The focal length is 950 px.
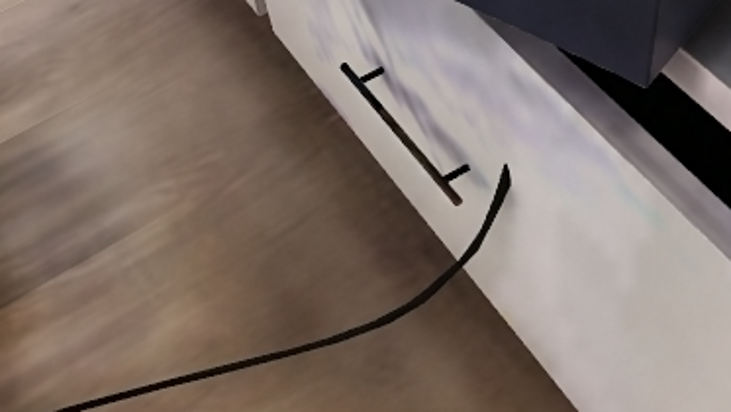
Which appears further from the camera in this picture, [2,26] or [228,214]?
[2,26]

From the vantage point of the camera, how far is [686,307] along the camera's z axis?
38.9 centimetres

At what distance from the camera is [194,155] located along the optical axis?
0.896 meters

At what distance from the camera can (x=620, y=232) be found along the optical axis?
41.0 cm

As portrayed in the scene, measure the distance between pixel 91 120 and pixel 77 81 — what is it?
6.0cm

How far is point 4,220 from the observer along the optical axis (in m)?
0.876

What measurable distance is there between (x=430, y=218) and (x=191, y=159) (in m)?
0.314

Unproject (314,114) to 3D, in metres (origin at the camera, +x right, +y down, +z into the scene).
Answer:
(-0.049, -0.088, 0.910)

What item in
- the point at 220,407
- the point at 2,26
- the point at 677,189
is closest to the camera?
the point at 677,189

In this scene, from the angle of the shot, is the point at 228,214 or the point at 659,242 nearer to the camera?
the point at 659,242

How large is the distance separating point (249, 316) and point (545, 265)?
1.130 feet

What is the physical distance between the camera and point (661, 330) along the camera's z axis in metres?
0.422

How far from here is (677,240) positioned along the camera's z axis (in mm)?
369

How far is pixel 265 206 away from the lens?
85.3 centimetres

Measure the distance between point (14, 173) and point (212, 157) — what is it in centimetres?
19.2

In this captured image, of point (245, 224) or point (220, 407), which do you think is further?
point (245, 224)

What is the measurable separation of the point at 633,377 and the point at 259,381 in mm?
357

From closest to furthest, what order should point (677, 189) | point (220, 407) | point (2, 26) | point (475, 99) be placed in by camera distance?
point (677, 189), point (475, 99), point (220, 407), point (2, 26)

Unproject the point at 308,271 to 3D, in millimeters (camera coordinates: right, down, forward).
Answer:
(-48, 56, 808)

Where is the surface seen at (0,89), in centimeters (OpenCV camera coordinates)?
(-37.4, -12.0, 97.6)

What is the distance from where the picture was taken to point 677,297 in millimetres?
392

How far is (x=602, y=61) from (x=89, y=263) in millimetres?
592

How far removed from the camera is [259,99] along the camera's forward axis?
3.049 ft
